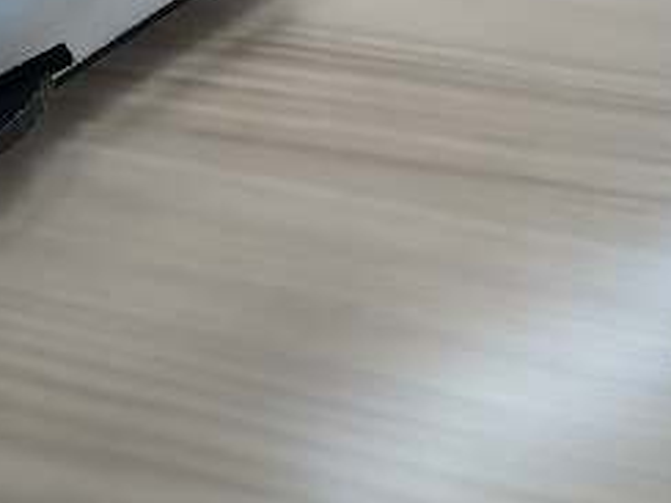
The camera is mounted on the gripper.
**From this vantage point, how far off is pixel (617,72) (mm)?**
182mm.

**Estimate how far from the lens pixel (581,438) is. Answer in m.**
0.14m.

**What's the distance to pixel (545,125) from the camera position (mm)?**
173mm.

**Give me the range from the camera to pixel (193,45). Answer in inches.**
7in.

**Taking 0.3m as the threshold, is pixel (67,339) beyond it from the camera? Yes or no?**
No.

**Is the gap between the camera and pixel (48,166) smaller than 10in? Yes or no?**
Yes.

